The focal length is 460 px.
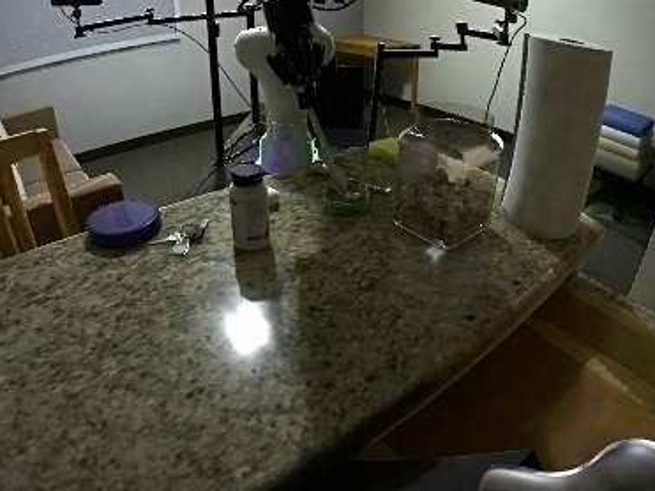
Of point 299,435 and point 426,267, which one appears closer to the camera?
point 299,435

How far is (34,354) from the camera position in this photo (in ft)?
1.347

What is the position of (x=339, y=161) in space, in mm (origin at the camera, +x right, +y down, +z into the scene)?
(25, -160, 876)

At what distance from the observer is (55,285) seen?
0.514 m

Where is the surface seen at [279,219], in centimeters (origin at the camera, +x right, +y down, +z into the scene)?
(-7.0, -3.8, 67.6)

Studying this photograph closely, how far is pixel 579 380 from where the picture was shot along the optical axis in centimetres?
53.0

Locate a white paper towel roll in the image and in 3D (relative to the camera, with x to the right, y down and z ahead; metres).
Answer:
[557, 90], at (0.312, -0.197, 0.542)

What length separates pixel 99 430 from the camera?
0.346 meters

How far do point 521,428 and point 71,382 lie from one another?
0.485m

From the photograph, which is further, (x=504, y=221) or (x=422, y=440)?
(x=504, y=221)

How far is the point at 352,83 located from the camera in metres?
1.767

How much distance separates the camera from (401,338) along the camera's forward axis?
1.544ft

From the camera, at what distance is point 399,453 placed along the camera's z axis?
0.451 metres

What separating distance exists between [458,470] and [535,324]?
41.1 cm

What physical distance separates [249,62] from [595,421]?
1.034 metres

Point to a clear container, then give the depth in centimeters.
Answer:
(436, 202), 58.9 centimeters

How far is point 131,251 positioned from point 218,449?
0.343m

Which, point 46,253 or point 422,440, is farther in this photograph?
point 46,253

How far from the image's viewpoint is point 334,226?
662 mm
